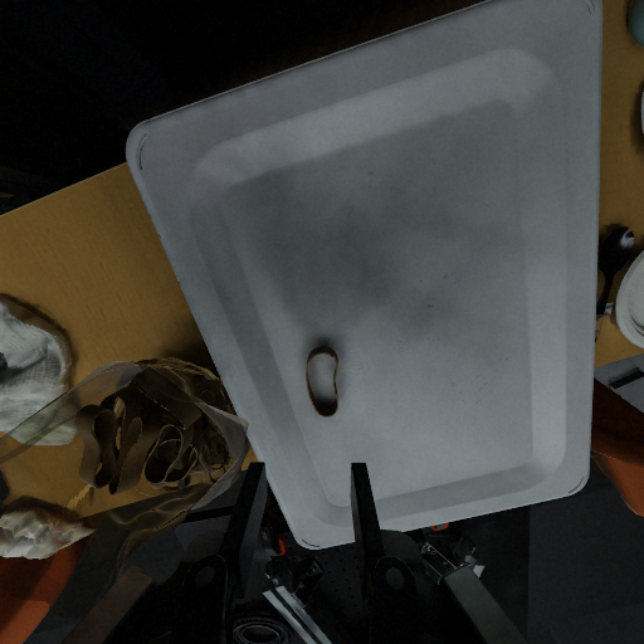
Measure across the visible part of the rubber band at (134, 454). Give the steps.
Real size ≈ 1.7 cm
Endpoints: (121, 449), (144, 459)
Apparent size = sqrt((144 - 121)^2 + (459 - 449)^2) = 25 px
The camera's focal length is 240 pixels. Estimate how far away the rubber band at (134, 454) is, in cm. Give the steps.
Distance from the camera = focal length * real size / apparent size = 240 * 1.7 / 25 = 16.3 cm
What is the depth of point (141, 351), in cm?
34.4
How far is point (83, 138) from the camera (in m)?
0.420
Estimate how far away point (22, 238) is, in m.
0.300
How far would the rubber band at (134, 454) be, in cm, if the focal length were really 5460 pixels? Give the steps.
Distance from the camera = focal length * real size / apparent size = 5460 * 1.7 / 25 = 371.3 cm
